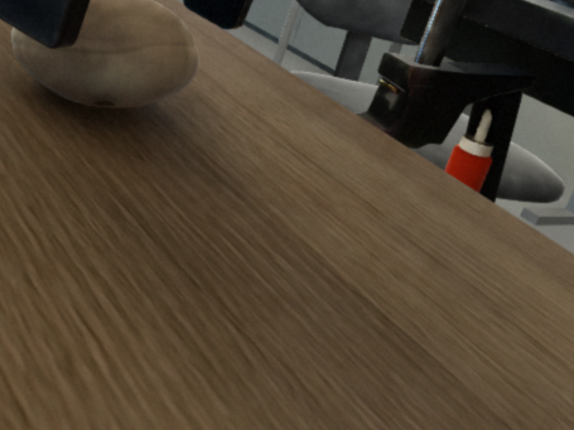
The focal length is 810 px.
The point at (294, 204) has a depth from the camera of 217 mm.
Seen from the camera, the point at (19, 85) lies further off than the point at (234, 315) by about 78 mm.
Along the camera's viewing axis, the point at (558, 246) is 261 mm out.
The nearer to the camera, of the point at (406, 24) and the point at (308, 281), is the point at (308, 281).
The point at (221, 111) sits 275 mm from the camera.
